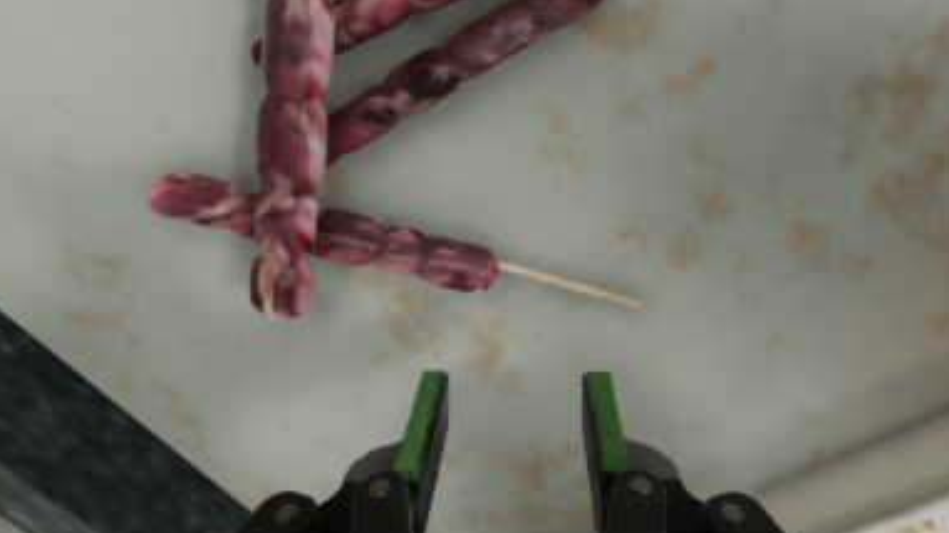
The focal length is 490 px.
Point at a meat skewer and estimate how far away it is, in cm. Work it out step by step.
Position in the image: (303, 132)
Edges: (263, 16), (334, 20)
Size in the image = √((334 - 263)² + (20 - 16)²) = 71 px
Actual size ≈ 2.2 cm
Depth = focal length · actual size / size in the image = 490 · 2.2 / 71 = 15.2 cm
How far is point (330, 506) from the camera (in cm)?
11.2
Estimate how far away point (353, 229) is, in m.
0.205
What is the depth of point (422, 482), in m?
0.116
